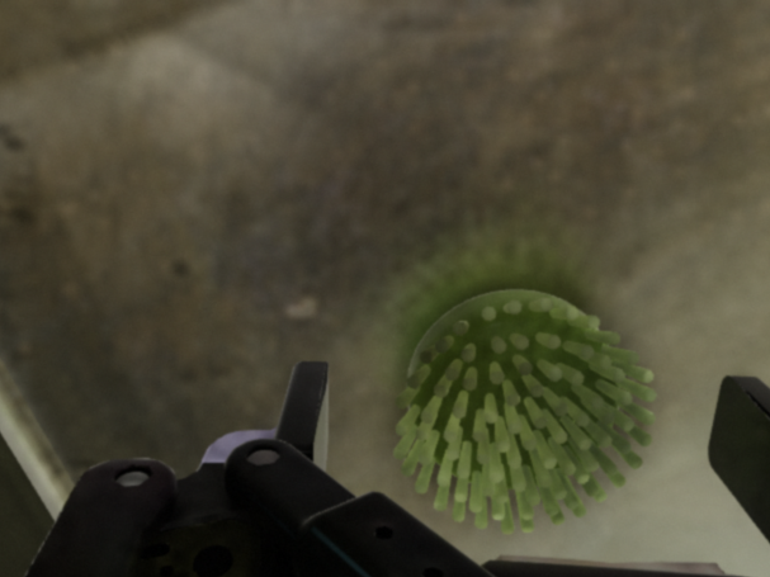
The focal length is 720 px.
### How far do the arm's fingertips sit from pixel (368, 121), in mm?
71

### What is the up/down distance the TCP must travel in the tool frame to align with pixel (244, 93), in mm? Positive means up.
+65

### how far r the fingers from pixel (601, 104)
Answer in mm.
70

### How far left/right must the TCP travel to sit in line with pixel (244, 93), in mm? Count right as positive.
-64

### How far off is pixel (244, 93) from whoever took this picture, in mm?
169

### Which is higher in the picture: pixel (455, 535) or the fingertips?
the fingertips

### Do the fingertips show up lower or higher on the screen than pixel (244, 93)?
lower

